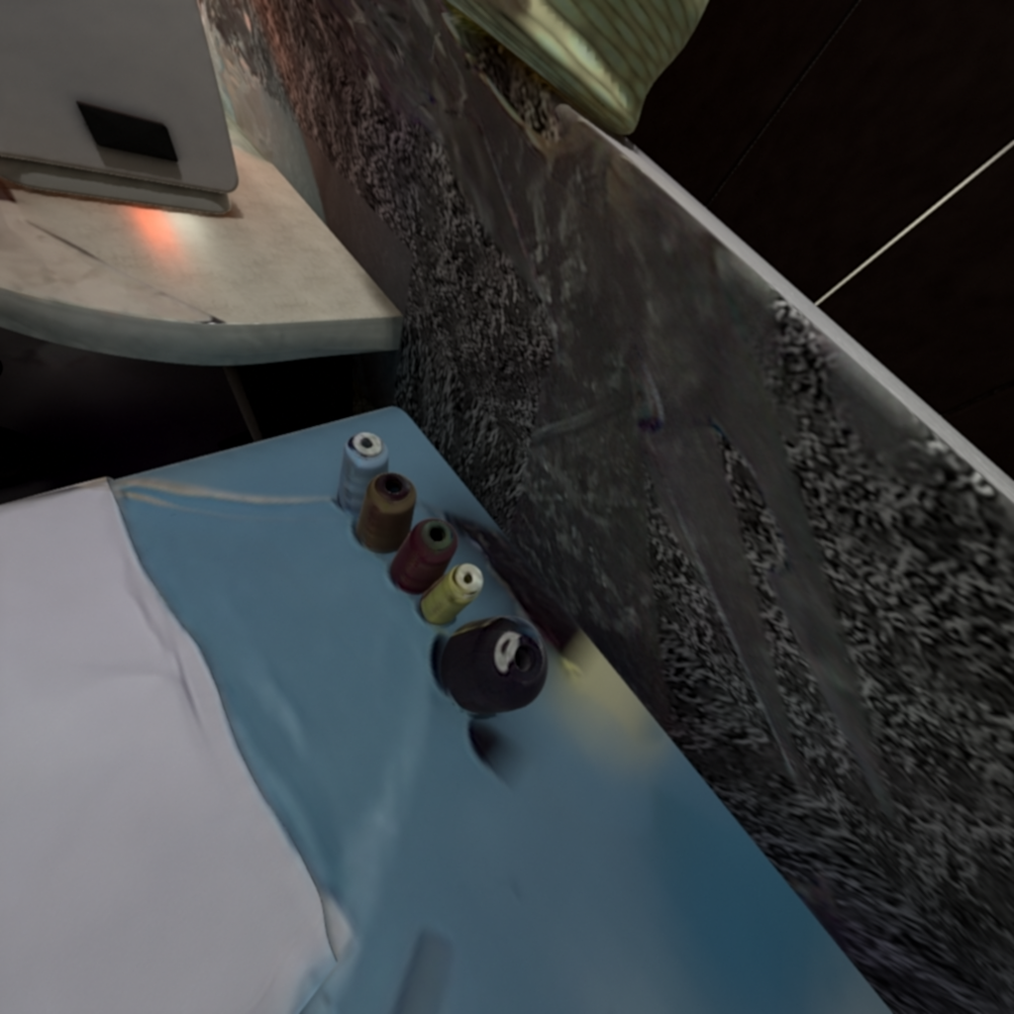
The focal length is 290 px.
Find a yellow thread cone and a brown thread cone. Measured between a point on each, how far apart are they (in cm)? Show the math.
Yellow thread cone: at (453, 602), depth: about 27.0 cm
Brown thread cone: at (392, 499), depth: about 27.4 cm
Gap in the image plane: about 11.0 cm
Depth gap = 27.4 - 27.0 = 0.4 cm
Total distance = sqrt(gap in the image plane^2 + depth gap^2) = sqrt(11.0^2 + 0.4^2) = 11.0 cm
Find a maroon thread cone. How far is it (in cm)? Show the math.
Pixel: (434, 537)
Edges: (403, 542), (445, 570)
Apparent size = sqrt((445 - 403)^2 + (570 - 542)^2) = 50 px
Actual size: about 5.2 cm
Distance from the camera = focal length * actual size / apparent size = 290 * 5.2 / 50 = 30.2 cm
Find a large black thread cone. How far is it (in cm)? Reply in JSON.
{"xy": [510, 649], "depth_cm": 24.7}
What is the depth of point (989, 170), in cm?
20.8
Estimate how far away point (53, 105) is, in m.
0.221
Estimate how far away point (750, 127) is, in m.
0.265
